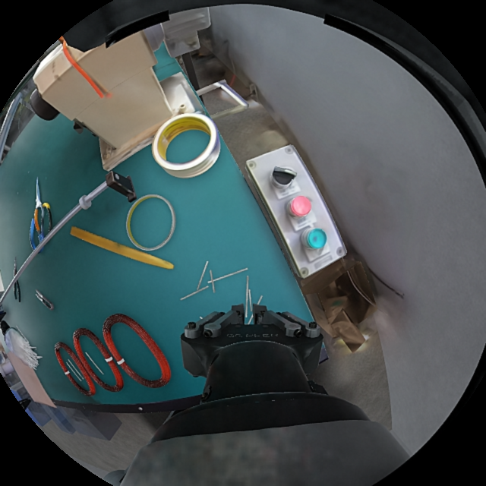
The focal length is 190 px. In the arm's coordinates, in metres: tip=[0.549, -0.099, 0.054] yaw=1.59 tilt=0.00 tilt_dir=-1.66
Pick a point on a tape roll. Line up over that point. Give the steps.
Tape roll: at (183, 124)
Where the gripper would land: (247, 299)
Offset right in the picture ≈ -0.101 m
Offset up in the picture ≈ 0.253 m
Picture right, in the arm's axes = (cos(yaw), sin(yaw)) = (cos(1.59), sin(1.59)) = (-0.019, 1.000)
Picture up, in the arm's axes = (-sin(yaw), cos(yaw)) = (-1.000, -0.019)
Move = offset right × picture right + offset up × picture up = -0.101 × (-0.019, 1.000) + 0.253 × (-1.000, -0.019) = (-0.251, -0.106) m
New position = tip + move = (0.549, -0.099) + (-0.251, -0.106) = (0.298, -0.205) m
Length of the move = √((-0.251)² + (-0.106)²) = 0.272 m
Lined up already (within 0.02 m)? 0.272 ≥ 0.02, so no
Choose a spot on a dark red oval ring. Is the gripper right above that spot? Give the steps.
Dark red oval ring: at (115, 389)
Where the gripper would land: (247, 299)
Offset right in the picture ≈ -0.254 m
Offset up in the picture ≈ -0.220 m
Picture right, in the arm's axes = (cos(yaw), sin(yaw)) = (cos(1.59), sin(1.59)) = (-0.019, 1.000)
Picture up, in the arm's axes = (-sin(yaw), cos(yaw)) = (-1.000, -0.019)
Move = offset right × picture right + offset up × picture up = -0.254 × (-0.019, 1.000) + (-0.220) × (-1.000, -0.019) = (0.225, -0.250) m
New position = tip + move = (0.549, -0.099) + (0.225, -0.250) = (0.774, -0.349) m
Length of the move = √(0.225² + (-0.250)²) = 0.336 m
Lined up (within 0.02 m)? 0.336 ≥ 0.02, so no
